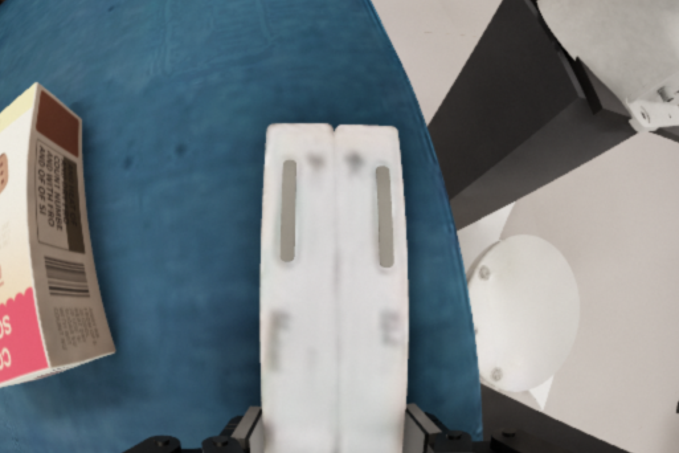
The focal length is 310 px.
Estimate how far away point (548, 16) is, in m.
0.152
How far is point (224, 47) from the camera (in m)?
0.155
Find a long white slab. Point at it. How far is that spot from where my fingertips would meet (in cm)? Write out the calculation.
Where the fingertips would meet: at (332, 429), depth ≈ 12.4 cm
Long white slab: at (340, 315), depth ≈ 12.0 cm
Forward = object depth − fingertip depth = 12.0 − 12.4 = -0.4 cm
Right of the fingertips ≈ 0.2 cm
Down from the fingertips ≈ -5.3 cm
Distance = √(forward² + right² + down²) = √((-0.4)² + 0.2² + (-5.3)²) = 5.3 cm
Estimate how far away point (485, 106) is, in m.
0.293
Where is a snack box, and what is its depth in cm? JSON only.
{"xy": [12, 248], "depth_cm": 9.1}
